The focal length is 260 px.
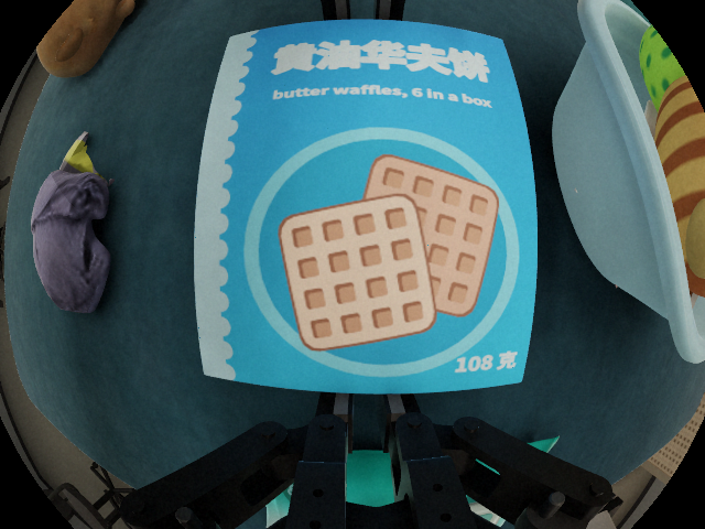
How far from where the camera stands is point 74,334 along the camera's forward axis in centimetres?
14.7

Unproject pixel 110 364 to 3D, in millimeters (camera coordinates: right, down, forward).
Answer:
(-205, 84, 146)

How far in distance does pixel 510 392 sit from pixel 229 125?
0.22 m

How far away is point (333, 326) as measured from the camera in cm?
9.1

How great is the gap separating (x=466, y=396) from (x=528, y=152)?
0.14 metres

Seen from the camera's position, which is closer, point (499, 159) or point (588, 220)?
point (499, 159)

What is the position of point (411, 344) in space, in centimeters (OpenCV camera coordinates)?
(2.1, 2.9, 9.1)

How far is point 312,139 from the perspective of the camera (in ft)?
0.29

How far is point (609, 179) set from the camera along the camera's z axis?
3.09 inches

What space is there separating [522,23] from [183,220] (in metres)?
0.33

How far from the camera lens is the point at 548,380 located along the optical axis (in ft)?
0.46

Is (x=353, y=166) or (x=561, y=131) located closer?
(x=353, y=166)

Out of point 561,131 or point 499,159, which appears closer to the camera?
point 499,159

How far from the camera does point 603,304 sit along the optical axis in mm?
138

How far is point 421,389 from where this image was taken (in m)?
0.09

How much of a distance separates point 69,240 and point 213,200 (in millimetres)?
151

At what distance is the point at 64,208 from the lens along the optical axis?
10.6 cm
